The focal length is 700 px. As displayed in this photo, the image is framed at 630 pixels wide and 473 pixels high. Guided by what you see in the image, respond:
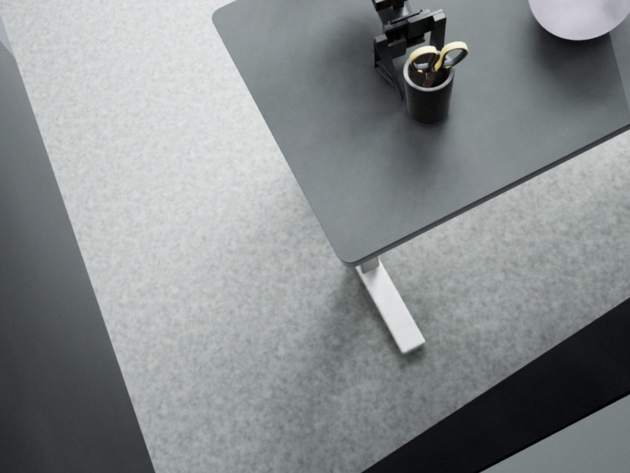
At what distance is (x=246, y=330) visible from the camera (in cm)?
196.2

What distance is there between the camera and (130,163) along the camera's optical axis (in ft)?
7.343

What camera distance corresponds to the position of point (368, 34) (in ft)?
4.188

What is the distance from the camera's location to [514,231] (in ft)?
6.431

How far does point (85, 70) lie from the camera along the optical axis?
7.934 feet

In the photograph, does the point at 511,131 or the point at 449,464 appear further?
the point at 449,464

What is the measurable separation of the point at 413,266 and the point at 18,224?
3.439ft

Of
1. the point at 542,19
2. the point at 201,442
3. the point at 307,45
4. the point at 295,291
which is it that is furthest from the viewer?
the point at 295,291

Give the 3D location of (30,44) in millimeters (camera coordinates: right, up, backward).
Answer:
(-1026, 694, -2503)

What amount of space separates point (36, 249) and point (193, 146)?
2.108 feet

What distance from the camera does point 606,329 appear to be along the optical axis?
1797 mm

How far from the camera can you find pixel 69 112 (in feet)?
7.730

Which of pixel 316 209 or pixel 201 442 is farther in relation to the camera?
pixel 201 442

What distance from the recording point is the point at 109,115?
2326 mm

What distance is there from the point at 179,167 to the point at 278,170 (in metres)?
0.321

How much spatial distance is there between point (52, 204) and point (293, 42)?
1.121 metres

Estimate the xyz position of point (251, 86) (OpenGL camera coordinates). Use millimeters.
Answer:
(-116, 275, -1269)
